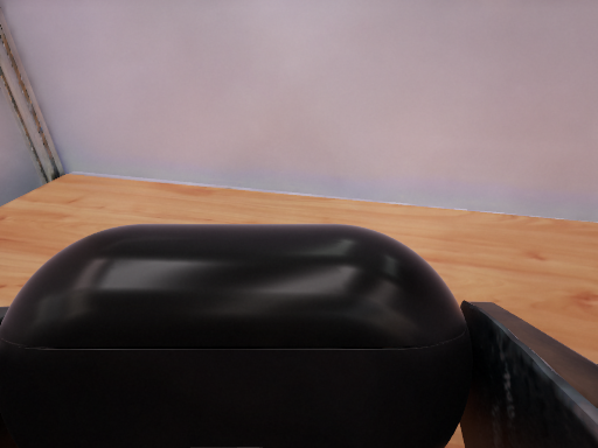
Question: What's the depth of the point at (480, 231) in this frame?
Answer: Roughly 440 mm.

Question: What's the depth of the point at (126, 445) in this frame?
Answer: Roughly 47 mm.

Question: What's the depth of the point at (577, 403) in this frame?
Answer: Roughly 37 mm.

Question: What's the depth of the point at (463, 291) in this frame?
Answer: Roughly 354 mm.

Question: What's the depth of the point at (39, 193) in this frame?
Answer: Roughly 595 mm.

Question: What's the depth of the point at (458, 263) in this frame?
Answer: Roughly 391 mm.

